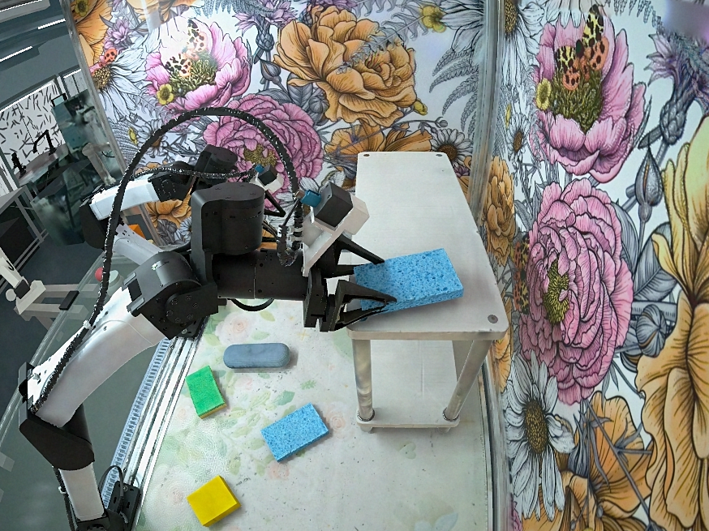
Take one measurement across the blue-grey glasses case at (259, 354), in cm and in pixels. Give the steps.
Actual size ≈ 15.9 cm
Opposite edges: (223, 356), (290, 354)
Size in the image = √((290 − 223)² + (356 − 354)²) = 67 px
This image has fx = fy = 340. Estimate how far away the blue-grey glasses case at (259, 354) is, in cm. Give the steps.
Depth = focal length × actual size / size in the image = 340 × 15.9 / 67 = 80.7 cm
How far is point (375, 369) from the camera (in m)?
0.676
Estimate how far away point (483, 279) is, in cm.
42.1
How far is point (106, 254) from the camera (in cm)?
29.4
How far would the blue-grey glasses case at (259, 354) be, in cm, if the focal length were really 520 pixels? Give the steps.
Depth = focal length × actual size / size in the image = 520 × 15.9 / 67 = 123.4 cm
